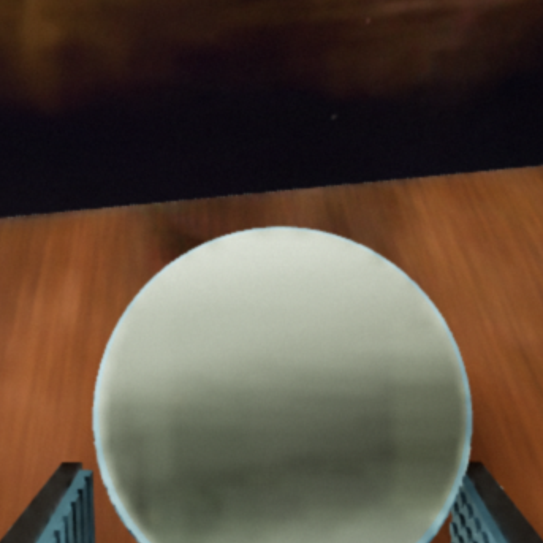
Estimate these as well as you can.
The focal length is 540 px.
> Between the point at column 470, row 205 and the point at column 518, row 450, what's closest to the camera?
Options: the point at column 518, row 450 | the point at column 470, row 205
the point at column 518, row 450
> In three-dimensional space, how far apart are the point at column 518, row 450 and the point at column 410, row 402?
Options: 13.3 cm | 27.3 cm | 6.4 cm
13.3 cm
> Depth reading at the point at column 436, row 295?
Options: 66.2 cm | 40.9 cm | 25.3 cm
25.3 cm
